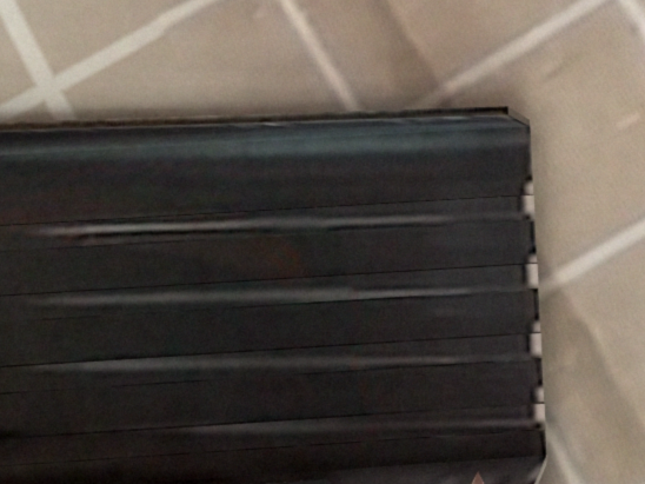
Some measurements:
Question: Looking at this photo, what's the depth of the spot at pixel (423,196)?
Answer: Approximately 21.7 cm

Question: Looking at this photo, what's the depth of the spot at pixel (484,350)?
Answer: Approximately 21.3 cm

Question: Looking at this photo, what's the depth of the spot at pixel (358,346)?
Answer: Approximately 21.5 cm

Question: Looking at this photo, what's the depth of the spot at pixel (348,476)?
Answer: Approximately 21.2 cm

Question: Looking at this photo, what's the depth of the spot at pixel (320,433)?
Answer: Approximately 21.5 cm

